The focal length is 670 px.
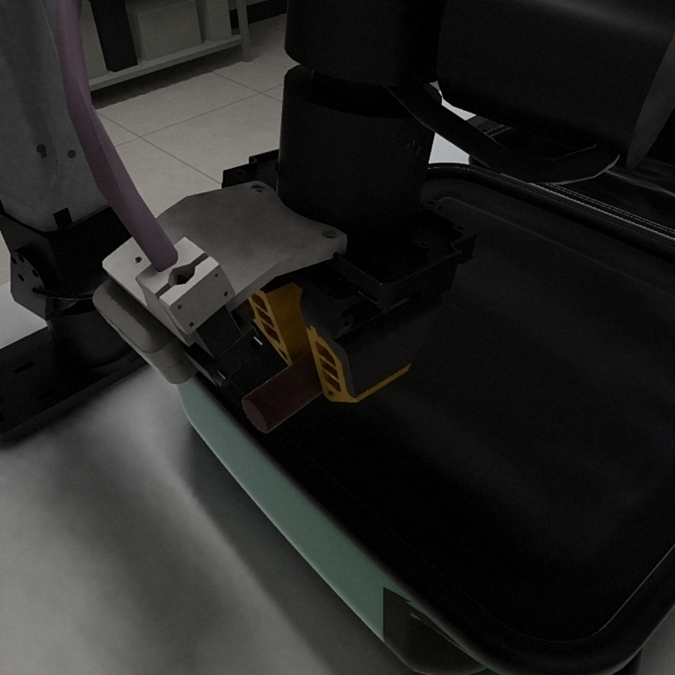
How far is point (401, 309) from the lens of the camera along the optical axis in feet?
0.915

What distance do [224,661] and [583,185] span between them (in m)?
0.598

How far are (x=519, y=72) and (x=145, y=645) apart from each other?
347 mm

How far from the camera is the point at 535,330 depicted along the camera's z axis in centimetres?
42.7

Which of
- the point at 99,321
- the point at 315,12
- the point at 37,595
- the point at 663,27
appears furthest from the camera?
the point at 99,321

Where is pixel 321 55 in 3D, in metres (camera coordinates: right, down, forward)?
(-0.005, -0.088, 0.210)

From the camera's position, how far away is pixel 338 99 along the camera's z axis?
0.226 m

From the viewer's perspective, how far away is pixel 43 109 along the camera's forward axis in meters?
0.375

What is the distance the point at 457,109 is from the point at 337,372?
2.322 feet

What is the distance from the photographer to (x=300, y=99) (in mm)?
225

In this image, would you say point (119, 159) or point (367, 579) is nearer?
point (119, 159)

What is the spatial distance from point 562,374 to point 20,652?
0.344m

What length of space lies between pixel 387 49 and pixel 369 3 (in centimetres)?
1.4

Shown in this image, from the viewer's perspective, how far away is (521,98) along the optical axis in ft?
0.599

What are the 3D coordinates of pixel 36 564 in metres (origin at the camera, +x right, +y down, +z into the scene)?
(-0.185, 0.139, 0.412)

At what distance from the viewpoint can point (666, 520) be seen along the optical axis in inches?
12.15

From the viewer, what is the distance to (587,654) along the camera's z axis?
252 millimetres

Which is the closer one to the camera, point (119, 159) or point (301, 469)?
point (119, 159)

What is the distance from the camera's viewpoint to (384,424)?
36.5 centimetres

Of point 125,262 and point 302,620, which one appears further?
point 302,620

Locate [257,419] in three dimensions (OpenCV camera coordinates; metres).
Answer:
(-0.036, 0.037, 0.304)

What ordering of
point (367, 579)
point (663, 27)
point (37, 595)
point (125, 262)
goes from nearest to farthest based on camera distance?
1. point (663, 27)
2. point (125, 262)
3. point (367, 579)
4. point (37, 595)

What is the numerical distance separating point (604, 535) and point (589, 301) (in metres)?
0.189
